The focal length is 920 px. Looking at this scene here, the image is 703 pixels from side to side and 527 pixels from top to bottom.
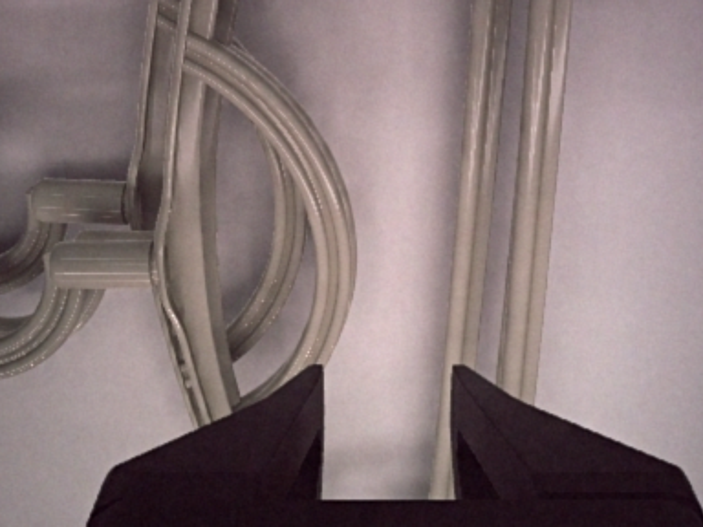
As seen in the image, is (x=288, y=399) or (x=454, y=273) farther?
(x=454, y=273)

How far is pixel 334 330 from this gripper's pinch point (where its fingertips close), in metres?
0.07

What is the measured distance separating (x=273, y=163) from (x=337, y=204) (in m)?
0.03

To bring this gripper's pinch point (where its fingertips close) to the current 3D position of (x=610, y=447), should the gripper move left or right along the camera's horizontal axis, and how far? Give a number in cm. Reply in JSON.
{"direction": "right", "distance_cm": 2.7}

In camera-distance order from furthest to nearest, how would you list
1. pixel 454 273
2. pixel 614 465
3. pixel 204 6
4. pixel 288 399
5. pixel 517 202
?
pixel 454 273, pixel 517 202, pixel 204 6, pixel 288 399, pixel 614 465

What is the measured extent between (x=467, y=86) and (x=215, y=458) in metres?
0.16

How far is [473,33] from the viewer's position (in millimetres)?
243

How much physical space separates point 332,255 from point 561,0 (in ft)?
0.28

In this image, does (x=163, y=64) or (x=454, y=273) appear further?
(x=454, y=273)

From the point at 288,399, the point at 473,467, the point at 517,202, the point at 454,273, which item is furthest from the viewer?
the point at 454,273

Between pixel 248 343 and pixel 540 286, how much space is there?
3.73 inches

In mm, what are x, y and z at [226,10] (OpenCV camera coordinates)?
(-32, -64, 233)

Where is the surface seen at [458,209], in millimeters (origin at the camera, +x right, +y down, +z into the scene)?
(31, -16, 266)

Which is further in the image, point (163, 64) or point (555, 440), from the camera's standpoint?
point (163, 64)

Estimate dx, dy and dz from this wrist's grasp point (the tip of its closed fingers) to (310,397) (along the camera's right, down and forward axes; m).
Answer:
(-0.014, -0.004, -0.032)

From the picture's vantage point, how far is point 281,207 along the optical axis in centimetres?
26.8

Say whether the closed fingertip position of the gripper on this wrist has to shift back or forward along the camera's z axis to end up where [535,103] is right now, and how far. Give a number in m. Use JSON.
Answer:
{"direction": "forward", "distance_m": 0.042}

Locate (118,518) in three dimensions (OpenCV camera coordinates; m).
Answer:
(-0.026, 0.028, 0.102)

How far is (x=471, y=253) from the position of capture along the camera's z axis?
27.1 cm

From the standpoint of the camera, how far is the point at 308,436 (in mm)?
153

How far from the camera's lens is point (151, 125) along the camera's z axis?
261 mm

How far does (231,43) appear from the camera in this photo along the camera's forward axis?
23.7 cm

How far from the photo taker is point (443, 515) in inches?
4.02

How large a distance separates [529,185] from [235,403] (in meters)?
0.12

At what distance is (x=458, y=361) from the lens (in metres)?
0.29

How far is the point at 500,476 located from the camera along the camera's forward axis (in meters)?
0.13

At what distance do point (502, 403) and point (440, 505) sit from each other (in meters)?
0.04
